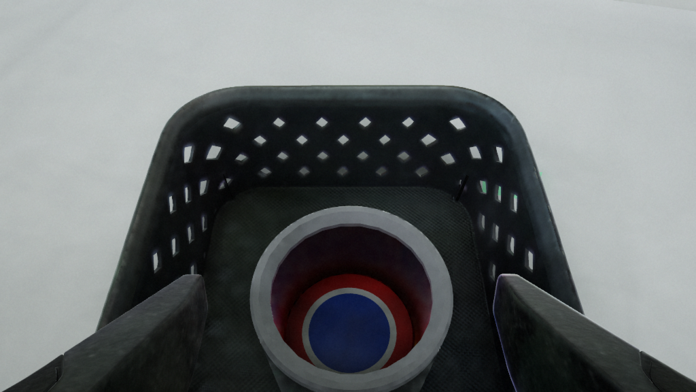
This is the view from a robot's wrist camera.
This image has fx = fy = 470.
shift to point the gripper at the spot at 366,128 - 0.01 metres right and 0.01 metres up
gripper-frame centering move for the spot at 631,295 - 0.12 metres right and 0.06 metres down
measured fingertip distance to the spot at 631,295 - 0.15 metres
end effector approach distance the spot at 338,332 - 0.02 metres
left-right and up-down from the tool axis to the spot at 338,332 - 0.00 metres left and 0.03 metres down
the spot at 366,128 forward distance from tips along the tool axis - 0.11 metres
